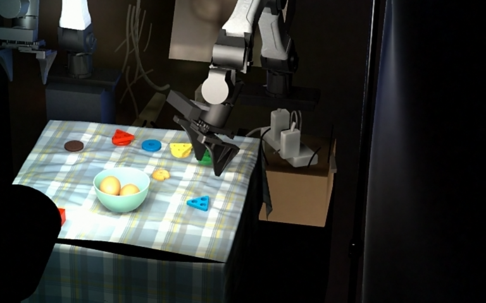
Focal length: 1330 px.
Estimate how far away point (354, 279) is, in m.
2.947
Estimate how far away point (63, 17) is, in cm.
319.6
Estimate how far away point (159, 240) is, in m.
2.703
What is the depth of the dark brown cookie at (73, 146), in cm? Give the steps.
Real size ~ 4.4 cm
Edge pixels: (64, 146), (83, 146)
Apparent size = 83 - 64 = 19 px
Distance from the camera = focal length * real size / apparent size = 1330 * 4.4 / 19 = 308.0 cm
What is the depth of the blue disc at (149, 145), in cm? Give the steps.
Real size ~ 4.4 cm
Edge pixels: (141, 145), (161, 145)
Apparent size = 161 - 141 = 20 px
Distance from the camera = focal length * real size / apparent size = 1330 * 4.4 / 20 = 292.6 cm
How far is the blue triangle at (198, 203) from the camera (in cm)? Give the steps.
Real size ~ 4.6 cm
Edge pixels: (186, 203), (208, 203)
Apparent size = 208 - 186 = 22 px
Distance from the camera = focal length * real size / apparent size = 1330 * 4.6 / 22 = 278.1 cm
